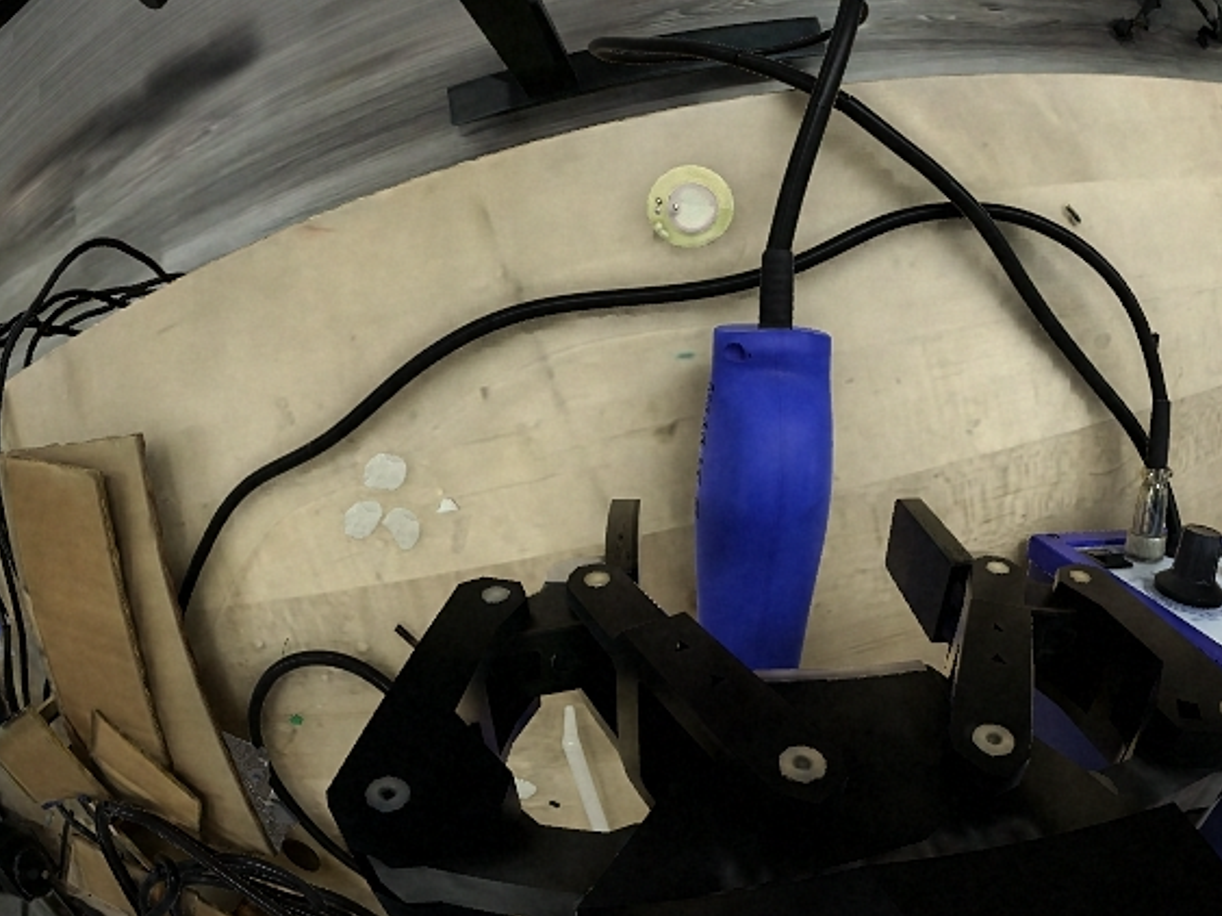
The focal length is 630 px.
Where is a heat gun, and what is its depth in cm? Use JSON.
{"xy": [762, 478], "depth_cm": 15.0}
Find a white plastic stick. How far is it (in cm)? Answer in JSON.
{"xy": [576, 758], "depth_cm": 22.0}
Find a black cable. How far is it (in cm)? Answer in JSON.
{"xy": [602, 46], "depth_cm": 24.3}
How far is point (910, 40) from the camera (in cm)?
102.1
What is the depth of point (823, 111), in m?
0.144
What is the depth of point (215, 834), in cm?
20.4
